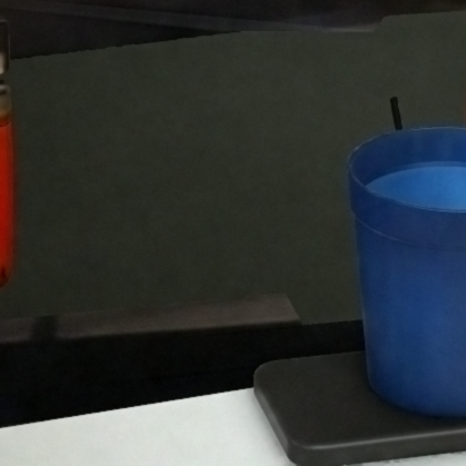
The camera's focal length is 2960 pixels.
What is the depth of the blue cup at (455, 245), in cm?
108.8
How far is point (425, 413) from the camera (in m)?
1.043
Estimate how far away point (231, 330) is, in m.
2.261
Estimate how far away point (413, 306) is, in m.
1.024
